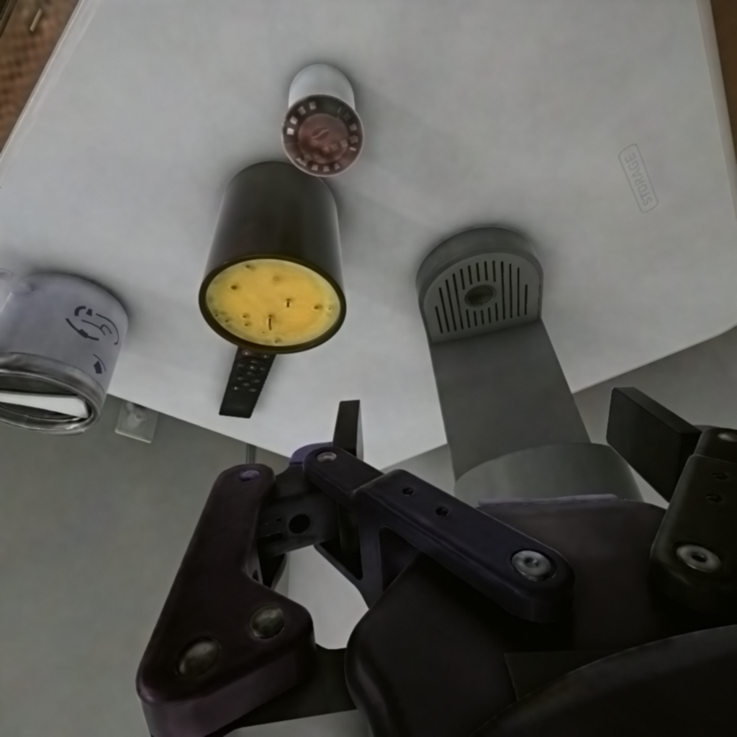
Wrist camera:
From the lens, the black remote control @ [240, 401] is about 52.5 centimeters away.
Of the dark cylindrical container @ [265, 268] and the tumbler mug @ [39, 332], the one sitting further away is the tumbler mug.
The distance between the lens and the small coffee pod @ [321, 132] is 24.5 centimeters.
